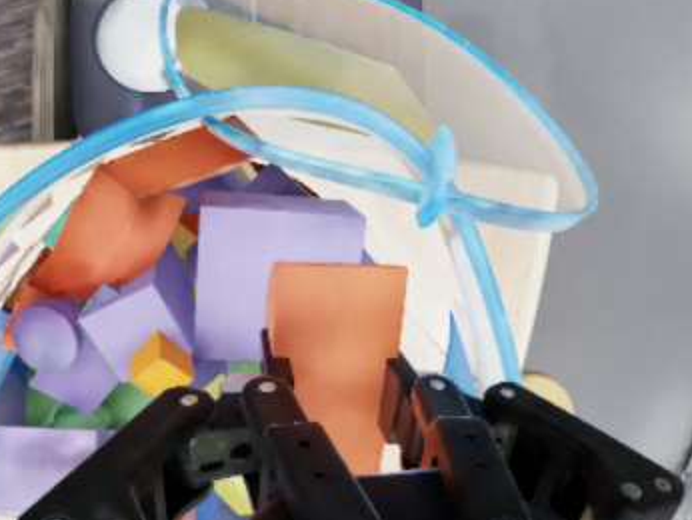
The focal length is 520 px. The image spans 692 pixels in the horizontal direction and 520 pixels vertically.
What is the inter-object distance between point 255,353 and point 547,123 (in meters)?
0.234

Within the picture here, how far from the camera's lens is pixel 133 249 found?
20.3 centimetres

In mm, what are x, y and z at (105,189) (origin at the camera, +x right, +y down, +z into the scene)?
(-98, -31, 197)

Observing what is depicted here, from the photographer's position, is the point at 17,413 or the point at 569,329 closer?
the point at 17,413

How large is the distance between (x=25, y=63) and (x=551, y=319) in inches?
70.37

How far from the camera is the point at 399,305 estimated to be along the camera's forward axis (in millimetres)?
144

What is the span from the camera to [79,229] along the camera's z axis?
200 mm

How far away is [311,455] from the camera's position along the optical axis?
88 millimetres

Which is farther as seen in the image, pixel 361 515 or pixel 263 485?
pixel 263 485

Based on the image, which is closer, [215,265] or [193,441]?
[193,441]

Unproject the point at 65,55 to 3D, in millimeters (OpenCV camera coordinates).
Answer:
(-429, -343, 702)

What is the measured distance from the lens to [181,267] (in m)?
0.267

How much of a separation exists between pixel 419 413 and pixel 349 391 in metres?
0.031

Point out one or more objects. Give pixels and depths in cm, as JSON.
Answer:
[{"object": "small orange cube", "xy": [165, 361], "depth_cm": 19.8}, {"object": "orange-red block", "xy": [91, 255], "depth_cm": 19.8}, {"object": "purple block", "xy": [99, 381], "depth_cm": 22.0}]

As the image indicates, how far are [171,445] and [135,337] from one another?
126 millimetres

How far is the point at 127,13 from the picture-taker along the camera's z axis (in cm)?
75.9

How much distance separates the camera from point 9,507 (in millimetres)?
188

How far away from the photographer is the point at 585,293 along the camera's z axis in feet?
5.558
